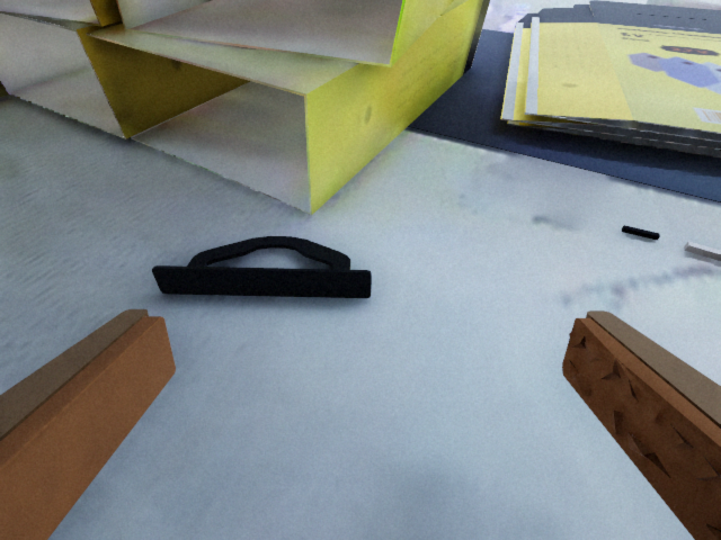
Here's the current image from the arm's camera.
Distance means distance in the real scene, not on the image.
From the spot at x=595, y=32 to the spot at x=21, y=447 it is 13.4 inches.
The range from the camera to the flat yellow box at x=637, y=46 is 8.9 inches.
Looking through the camera, the spot at x=160, y=142 is about 6.7 inches away.
In this photo, of the spot at x=595, y=32 and the spot at x=206, y=119, the one closer to the camera is the spot at x=206, y=119.
The camera sees the spot at x=130, y=65 at a depth of 6.2 inches.
Between the spot at x=114, y=11 and the spot at x=81, y=91, the more distant from the lens is the spot at x=81, y=91.
